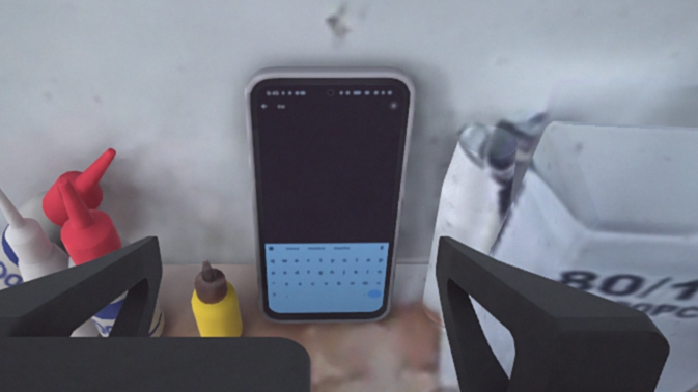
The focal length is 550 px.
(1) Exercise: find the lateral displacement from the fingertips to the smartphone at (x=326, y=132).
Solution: 1cm right.
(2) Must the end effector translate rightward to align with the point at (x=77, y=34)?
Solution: Nope.
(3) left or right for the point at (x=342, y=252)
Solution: Right.
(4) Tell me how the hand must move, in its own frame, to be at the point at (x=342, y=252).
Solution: 2cm right, 8cm down, 12cm forward.
